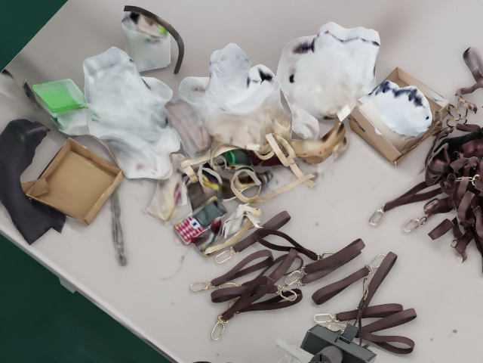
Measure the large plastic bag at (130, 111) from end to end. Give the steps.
True size: about 23.9 cm
Endpoints: (84, 75), (161, 135)
Size in the image = sqrt((161 - 84)^2 + (135 - 75)^2) = 98 px
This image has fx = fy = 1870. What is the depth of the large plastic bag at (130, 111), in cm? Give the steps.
Distance = focal length * true size / size in the image = 1870 * 23.9 / 98 = 456.1 cm
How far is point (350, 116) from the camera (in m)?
4.462
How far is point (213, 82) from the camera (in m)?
4.290
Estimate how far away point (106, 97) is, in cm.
434.8
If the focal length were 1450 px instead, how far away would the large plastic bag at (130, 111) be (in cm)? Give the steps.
Distance = focal length * true size / size in the image = 1450 * 23.9 / 98 = 353.6 cm
